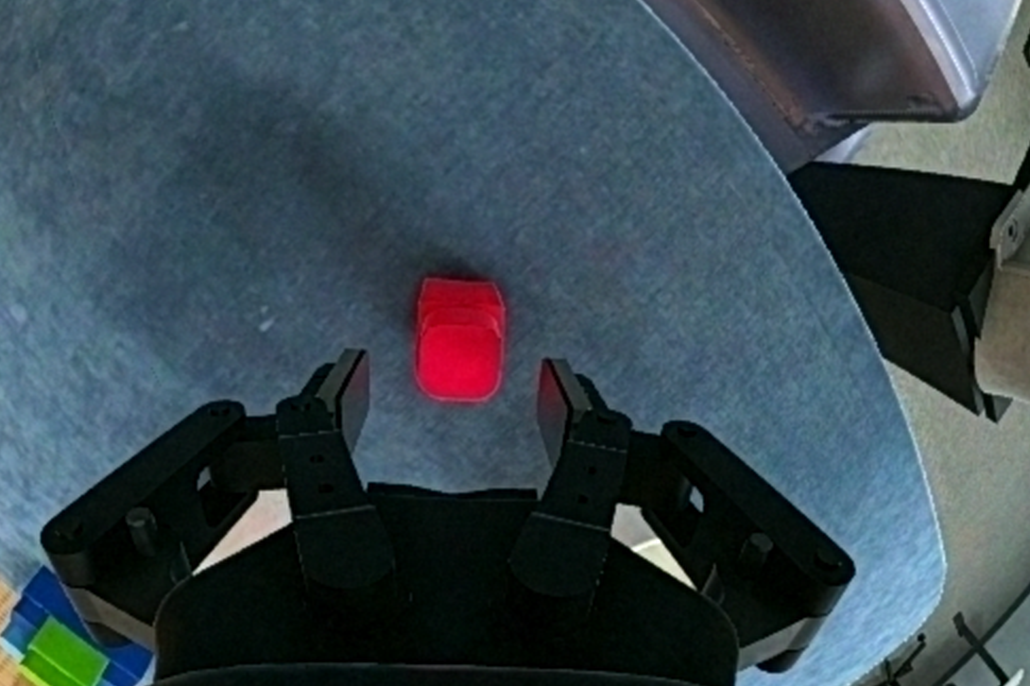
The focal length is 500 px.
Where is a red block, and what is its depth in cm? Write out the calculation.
Position in the image: (474, 336)
Edge pixels: (418, 337), (501, 342)
Span in the image = √((501 − 418)² + (342 − 337)²) = 83 px
True span ≈ 2.8 cm
Depth = focal length × true span / span in the image = 500 × 2.8 / 83 = 16.9 cm
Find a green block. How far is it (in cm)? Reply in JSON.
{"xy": [52, 663], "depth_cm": 22.9}
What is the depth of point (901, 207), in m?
0.325
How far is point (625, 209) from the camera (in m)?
0.212
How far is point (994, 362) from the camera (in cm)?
21.1
